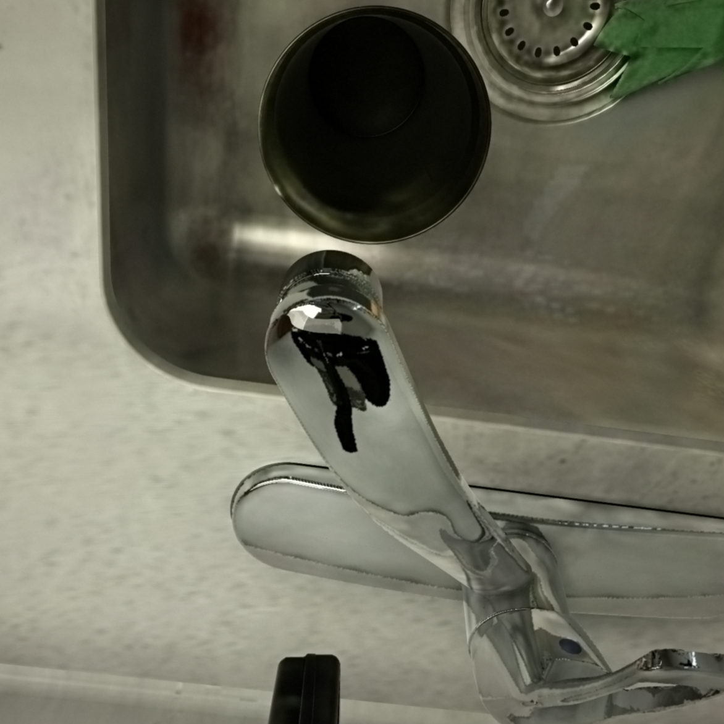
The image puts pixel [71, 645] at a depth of 0.404 m.
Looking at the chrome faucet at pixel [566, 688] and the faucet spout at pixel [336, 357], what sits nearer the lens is the faucet spout.
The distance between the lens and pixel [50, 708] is 0.405 m.
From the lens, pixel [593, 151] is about 0.422 m away.
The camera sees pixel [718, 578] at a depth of 0.357 m.
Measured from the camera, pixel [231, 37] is 0.394 m away.
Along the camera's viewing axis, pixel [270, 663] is 0.409 m out.
